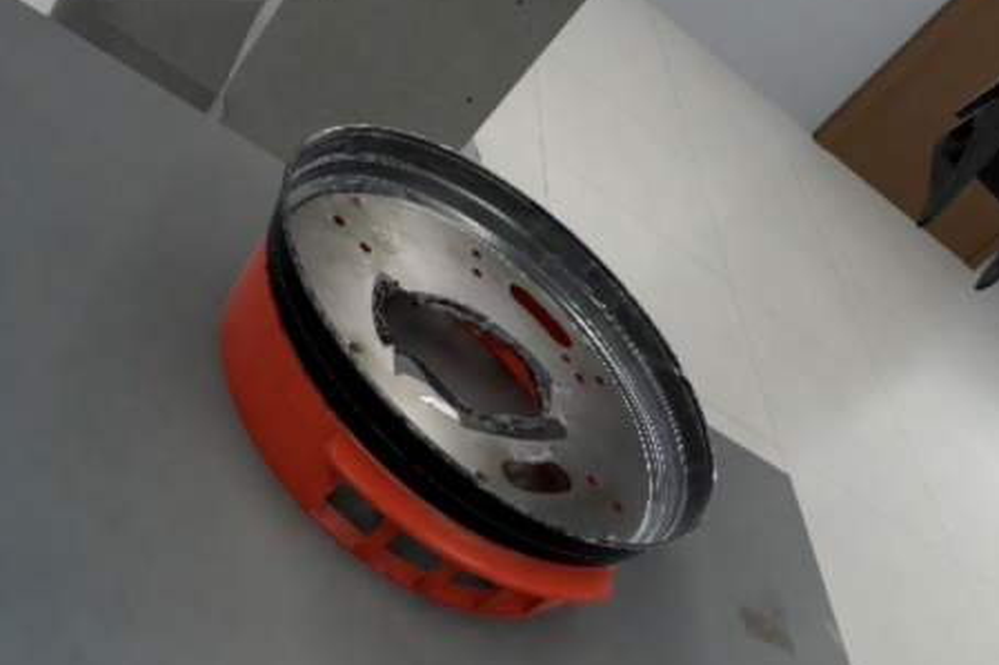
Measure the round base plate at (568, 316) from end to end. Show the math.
Real span ≈ 19.4 cm
Opposite edges: (276, 208), (628, 560)
Span in the image = √((628 − 276)² + (560 − 208)²) = 498 px
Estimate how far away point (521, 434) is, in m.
0.518
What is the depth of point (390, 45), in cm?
92.3
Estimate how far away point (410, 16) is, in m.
0.908
